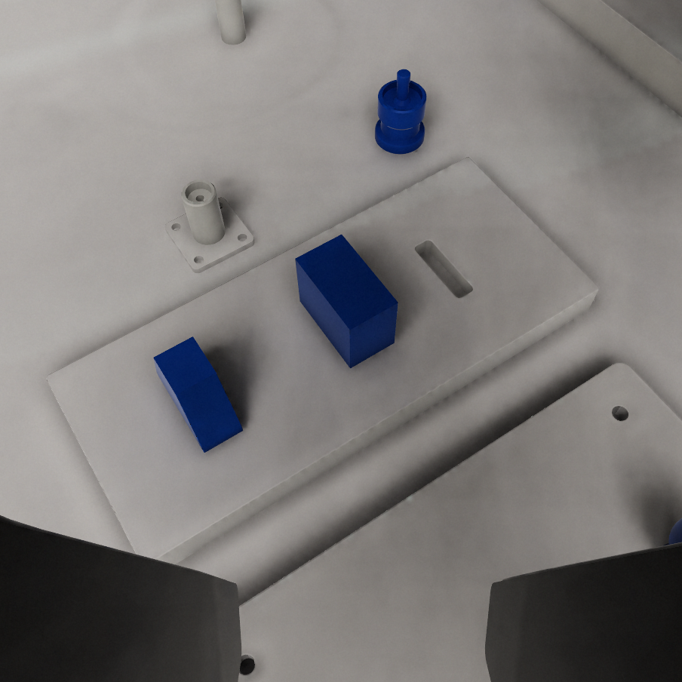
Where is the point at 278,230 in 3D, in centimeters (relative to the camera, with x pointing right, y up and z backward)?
(-1.6, 2.8, -19.3)

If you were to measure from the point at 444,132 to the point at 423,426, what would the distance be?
8.9 cm

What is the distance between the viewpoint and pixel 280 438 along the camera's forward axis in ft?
0.51

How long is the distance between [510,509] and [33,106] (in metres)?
0.17

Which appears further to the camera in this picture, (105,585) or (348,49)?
(348,49)

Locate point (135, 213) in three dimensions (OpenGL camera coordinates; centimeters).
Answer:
(-5.4, 3.3, -19.7)

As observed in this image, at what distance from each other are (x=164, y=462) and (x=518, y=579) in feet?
0.30

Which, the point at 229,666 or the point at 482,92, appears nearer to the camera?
the point at 229,666

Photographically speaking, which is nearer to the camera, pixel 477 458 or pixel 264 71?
pixel 477 458

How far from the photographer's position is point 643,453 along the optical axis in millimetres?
152

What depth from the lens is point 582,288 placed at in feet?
0.56

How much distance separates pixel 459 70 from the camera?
222 millimetres

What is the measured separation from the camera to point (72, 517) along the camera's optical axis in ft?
0.51

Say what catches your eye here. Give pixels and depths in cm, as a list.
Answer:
- stepped blue cylinder (403, 133): 20.1 cm
- blue block (198, 392): 14.4 cm

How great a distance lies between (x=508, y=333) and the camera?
166 mm

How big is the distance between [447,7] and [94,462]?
175mm

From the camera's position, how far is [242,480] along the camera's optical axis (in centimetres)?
15.0

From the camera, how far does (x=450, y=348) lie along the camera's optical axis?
0.17 m
